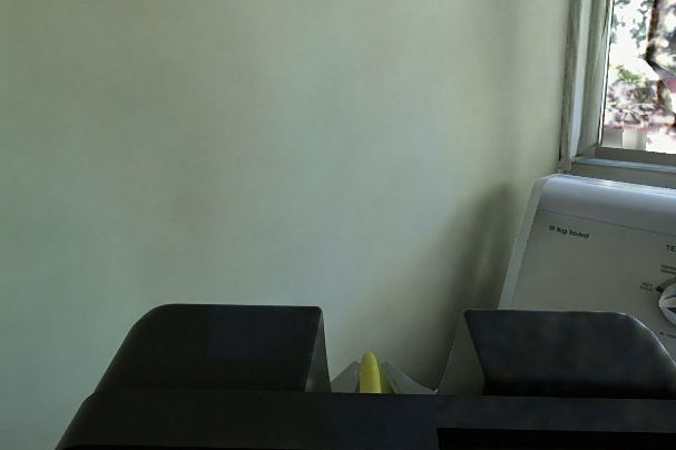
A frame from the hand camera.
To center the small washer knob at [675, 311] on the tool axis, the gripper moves 26.6 cm right and 16.3 cm down.
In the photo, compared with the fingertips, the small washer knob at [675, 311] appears higher.
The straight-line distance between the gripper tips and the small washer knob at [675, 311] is 37.1 cm.
